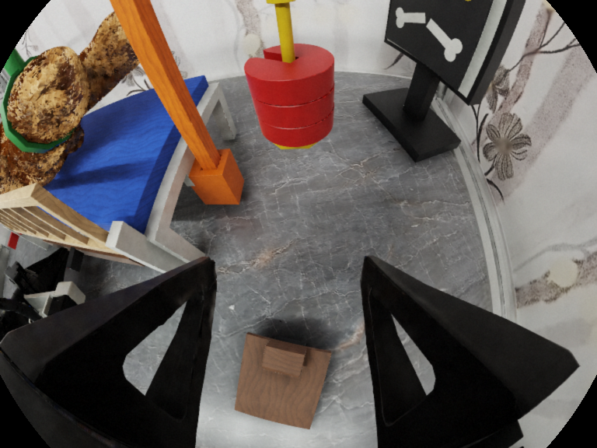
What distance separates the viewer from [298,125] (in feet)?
0.348

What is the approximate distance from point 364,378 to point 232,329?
0.129 meters

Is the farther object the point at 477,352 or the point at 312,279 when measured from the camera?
the point at 312,279

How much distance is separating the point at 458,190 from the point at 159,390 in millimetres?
323

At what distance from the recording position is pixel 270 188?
0.829ft

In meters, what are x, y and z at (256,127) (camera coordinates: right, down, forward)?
(-0.059, -0.133, 0.297)

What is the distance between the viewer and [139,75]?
0.368m

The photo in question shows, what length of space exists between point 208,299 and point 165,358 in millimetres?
29

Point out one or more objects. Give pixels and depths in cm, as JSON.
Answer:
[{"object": "hanger", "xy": [286, 40], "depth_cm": 7.9}, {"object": "brown board", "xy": [281, 382], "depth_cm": 15.8}, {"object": "weight", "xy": [285, 90], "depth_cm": 8.7}, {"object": "sling", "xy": [51, 145], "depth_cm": 9.1}, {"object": "orange wooden stand", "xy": [151, 47], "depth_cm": 7.9}]

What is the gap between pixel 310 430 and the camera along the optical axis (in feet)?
0.487

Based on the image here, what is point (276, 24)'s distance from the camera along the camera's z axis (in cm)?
31.0

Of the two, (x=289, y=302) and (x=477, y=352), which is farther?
(x=289, y=302)

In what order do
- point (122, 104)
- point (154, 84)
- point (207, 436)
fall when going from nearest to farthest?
1. point (154, 84)
2. point (207, 436)
3. point (122, 104)

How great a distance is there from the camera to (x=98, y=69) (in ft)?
0.363

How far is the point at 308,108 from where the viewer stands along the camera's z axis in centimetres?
9.8

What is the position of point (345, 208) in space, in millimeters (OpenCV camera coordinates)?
(49, -17, 237)

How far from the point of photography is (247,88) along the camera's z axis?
34.5 centimetres

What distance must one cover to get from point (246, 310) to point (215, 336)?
0.134ft
